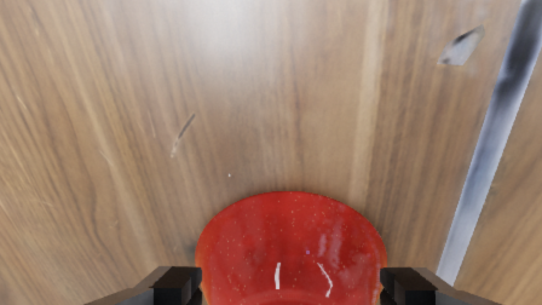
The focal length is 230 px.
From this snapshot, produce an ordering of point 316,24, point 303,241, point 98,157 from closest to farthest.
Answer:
point 316,24
point 303,241
point 98,157

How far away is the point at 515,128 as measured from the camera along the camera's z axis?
13.9 centimetres

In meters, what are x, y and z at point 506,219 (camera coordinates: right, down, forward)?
(0.174, 0.050, 0.167)

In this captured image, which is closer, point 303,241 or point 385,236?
point 303,241

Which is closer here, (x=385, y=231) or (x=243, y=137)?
(x=243, y=137)

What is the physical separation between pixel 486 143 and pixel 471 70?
0.164ft

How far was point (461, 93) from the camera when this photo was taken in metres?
0.133

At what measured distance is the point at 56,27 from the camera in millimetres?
135

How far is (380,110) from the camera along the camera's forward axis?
0.141 m

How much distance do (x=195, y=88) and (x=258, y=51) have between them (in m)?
0.045

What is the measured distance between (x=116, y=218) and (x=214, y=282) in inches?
3.92

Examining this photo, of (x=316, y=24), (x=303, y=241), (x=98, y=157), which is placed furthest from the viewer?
(x=98, y=157)

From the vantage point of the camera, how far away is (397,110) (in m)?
0.140

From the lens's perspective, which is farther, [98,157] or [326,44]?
[98,157]

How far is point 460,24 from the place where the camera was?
11.9cm

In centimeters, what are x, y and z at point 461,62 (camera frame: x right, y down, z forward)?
(10.6, -5.0, 12.6)

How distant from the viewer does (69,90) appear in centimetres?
15.0

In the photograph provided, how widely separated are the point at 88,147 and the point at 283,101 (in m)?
0.141

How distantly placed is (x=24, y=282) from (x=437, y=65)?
1.311 feet

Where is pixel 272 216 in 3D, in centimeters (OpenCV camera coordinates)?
(0.2, 4.3, 15.9)

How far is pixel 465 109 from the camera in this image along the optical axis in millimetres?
137

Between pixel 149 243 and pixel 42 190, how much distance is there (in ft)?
0.296

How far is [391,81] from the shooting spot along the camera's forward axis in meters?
0.133
